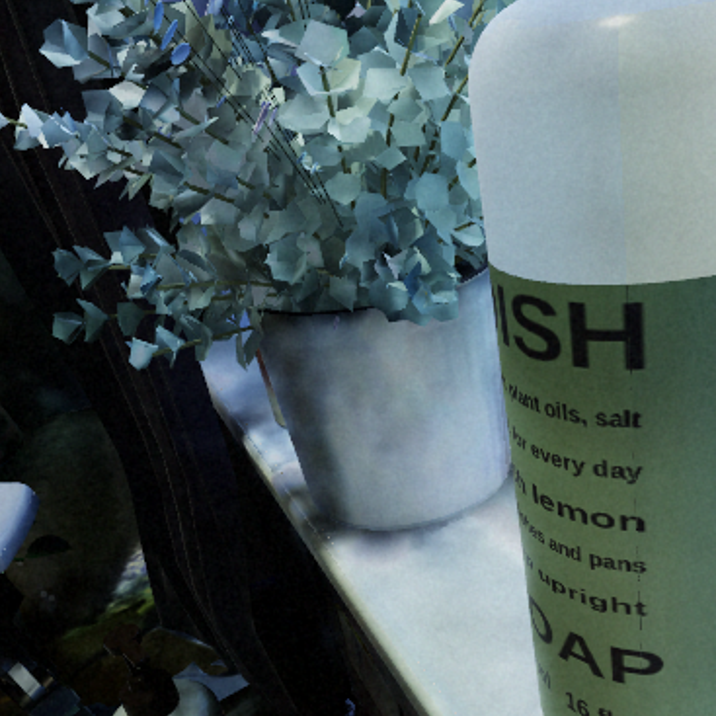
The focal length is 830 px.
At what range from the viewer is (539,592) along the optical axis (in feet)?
0.560

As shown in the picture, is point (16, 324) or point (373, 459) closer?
point (373, 459)

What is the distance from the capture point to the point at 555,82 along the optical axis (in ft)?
0.411

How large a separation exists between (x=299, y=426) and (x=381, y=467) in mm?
37

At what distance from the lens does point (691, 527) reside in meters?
0.141

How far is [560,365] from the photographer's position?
0.464 ft

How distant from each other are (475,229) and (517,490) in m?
0.155

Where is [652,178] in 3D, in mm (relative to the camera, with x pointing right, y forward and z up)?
(43, 123, 26)

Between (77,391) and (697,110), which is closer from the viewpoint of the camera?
(697,110)

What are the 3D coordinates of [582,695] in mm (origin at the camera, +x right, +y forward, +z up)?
(48, 168, -72)

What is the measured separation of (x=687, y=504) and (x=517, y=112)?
0.071 metres

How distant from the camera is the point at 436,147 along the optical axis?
0.306 m

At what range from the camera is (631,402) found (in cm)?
13.6

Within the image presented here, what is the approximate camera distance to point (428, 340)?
30.2cm

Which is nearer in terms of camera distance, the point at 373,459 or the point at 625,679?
the point at 625,679

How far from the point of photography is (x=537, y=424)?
0.152 meters

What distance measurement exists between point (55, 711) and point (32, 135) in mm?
446
